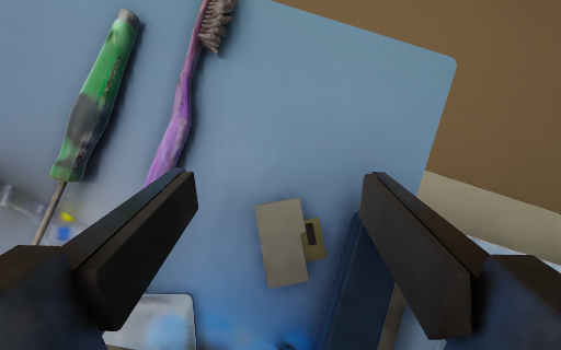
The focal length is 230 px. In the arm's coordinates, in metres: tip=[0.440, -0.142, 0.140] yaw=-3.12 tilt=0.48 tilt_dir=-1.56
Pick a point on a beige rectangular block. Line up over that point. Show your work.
Beige rectangular block: at (275, 226)
Spot straight below the gripper: (278, 192)
Gap right in the picture ≈ -0.001 m
Gap up in the picture ≈ -0.017 m
Picture right, in the arm's axes = (cos(yaw), sin(yaw)) = (cos(-3.12), sin(-3.12)) = (-1.000, -0.022)
Picture up, in the arm's axes = (-sin(yaw), cos(yaw)) = (0.022, -1.000)
Move = gap right × picture right + gap up × picture up = -0.001 × (-1.000, -0.022) + (-0.017) × (0.022, -1.000) = (0.001, 0.017) m
New position = tip + move = (0.440, -0.142) + (0.001, 0.017) = (0.441, -0.125) m
Length of the move = √(0.001² + 0.017²) = 0.017 m
Lined up to begin with (within 0.02 m)? 0.017 < 0.02, so yes
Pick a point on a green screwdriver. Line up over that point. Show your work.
Green screwdriver: at (105, 68)
Spot straight below the gripper: (278, 192)
Gap right in the picture ≈ -0.088 m
Gap up in the picture ≈ 0.060 m
Picture right, in the arm's axes = (cos(yaw), sin(yaw)) = (cos(-3.12), sin(-3.12)) = (-1.000, -0.022)
Picture up, in the arm's axes = (-sin(yaw), cos(yaw)) = (0.022, -1.000)
Move = gap right × picture right + gap up × picture up = -0.088 × (-1.000, -0.022) + 0.060 × (0.022, -1.000) = (0.089, -0.058) m
New position = tip + move = (0.440, -0.142) + (0.089, -0.058) = (0.529, -0.200) m
Length of the move = √(0.089² + (-0.058)²) = 0.106 m
Lined up to begin with (within 0.02 m)? 0.106 ≥ 0.02, so no
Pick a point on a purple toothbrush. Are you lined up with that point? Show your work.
Purple toothbrush: at (214, 18)
Spot straight below the gripper: (278, 192)
Gap right in the picture ≈ -0.035 m
Gap up in the picture ≈ 0.089 m
Picture right, in the arm's axes = (cos(yaw), sin(yaw)) = (cos(-3.12), sin(-3.12)) = (-1.000, -0.022)
Picture up, in the arm's axes = (-sin(yaw), cos(yaw)) = (0.022, -1.000)
Move = gap right × picture right + gap up × picture up = -0.035 × (-1.000, -0.022) + 0.089 × (0.022, -1.000) = (0.037, -0.088) m
New position = tip + move = (0.440, -0.142) + (0.037, -0.088) = (0.477, -0.230) m
Length of the move = √(0.037² + (-0.088)²) = 0.095 m
Lined up (within 0.02 m)? 0.095 ≥ 0.02, so no
